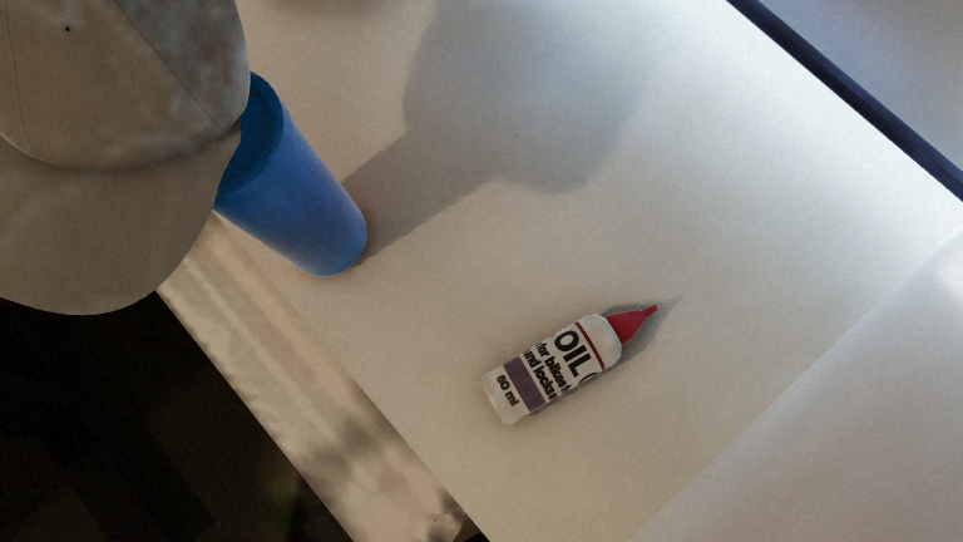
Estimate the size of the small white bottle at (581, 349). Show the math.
Actual size ~ 14.2 cm
Edges: (491, 403), (656, 306)
Size in the image = sqrt((656 - 491)**2 + (403 - 306)**2) = 191 px
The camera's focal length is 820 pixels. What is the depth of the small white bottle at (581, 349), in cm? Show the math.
Distance = focal length * actual size / size in the image = 820 * 14.2 / 191 = 61.0 cm
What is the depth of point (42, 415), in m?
1.400
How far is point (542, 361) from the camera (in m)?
0.591
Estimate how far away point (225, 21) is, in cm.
39.2
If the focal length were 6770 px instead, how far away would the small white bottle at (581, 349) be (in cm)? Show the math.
Distance = focal length * actual size / size in the image = 6770 * 14.2 / 191 = 503.3 cm
